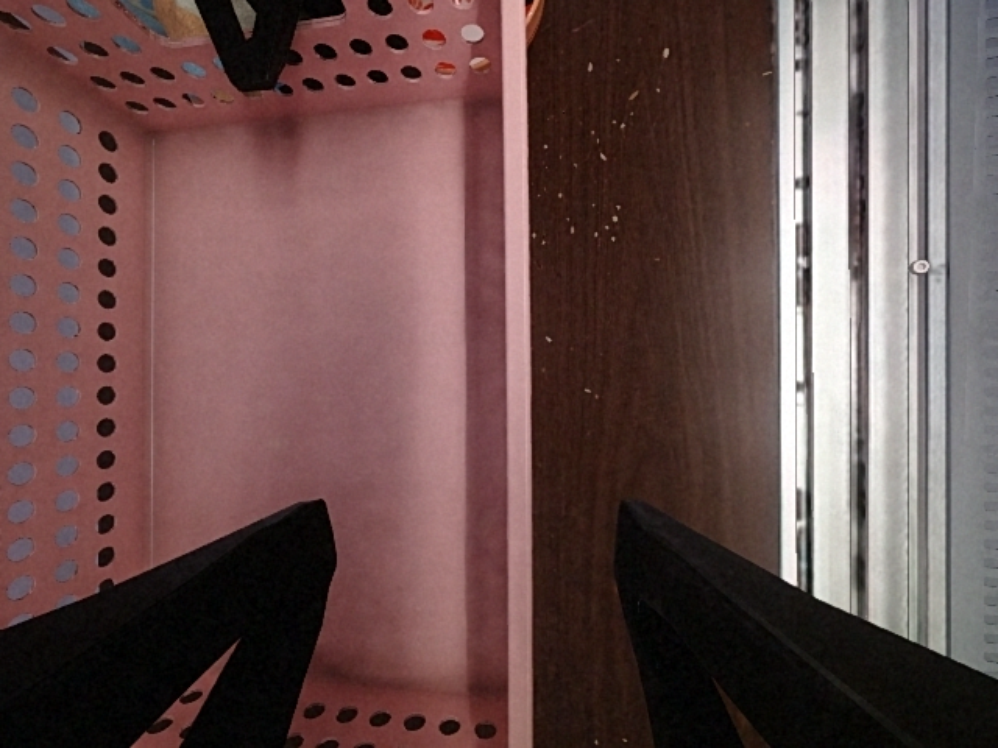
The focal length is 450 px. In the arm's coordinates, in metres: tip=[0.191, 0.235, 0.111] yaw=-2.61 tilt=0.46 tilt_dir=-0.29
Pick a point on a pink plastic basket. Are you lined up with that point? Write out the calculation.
Pink plastic basket: pixel (340, 303)
Going straight down, the gripper lands at: (529, 482)
Offset right in the image ≈ -0.110 m
Offset up in the image ≈ 0.059 m
Image right, in the arm's axes = (cos(yaw), sin(yaw)) = (cos(-2.61), sin(-2.61)) = (-0.862, -0.507)
Image up, in the arm's axes = (-sin(yaw), cos(yaw)) = (0.507, -0.862)
Move = offset right × image right + offset up × image up = -0.110 × (-0.862, -0.507) + 0.059 × (0.507, -0.862) = (0.125, 0.005) m
New position = tip + move = (0.191, 0.235) + (0.125, 0.005) = (0.316, 0.240) m
Distance to move = √(0.125² + 0.005²) = 0.125 m
Lined up (within 0.02 m)? 0.125 ≥ 0.02, so no
